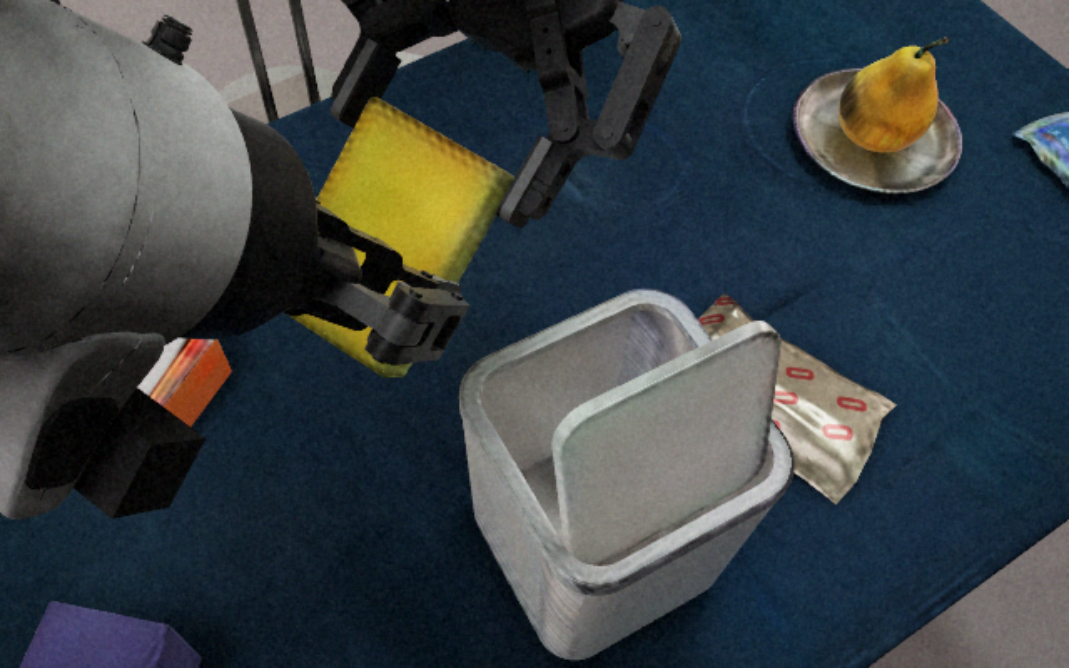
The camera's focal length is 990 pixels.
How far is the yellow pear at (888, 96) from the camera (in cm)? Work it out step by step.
Real size ~ 8.2 cm
Edge pixels: (881, 151), (895, 52)
Apparent size = sqrt((895 - 881)**2 + (151 - 52)**2) = 100 px
Depth = focal length * real size / apparent size = 990 * 8.2 / 100 = 81.2 cm
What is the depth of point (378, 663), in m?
0.600
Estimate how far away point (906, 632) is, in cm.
62.3
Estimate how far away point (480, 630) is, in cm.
61.3
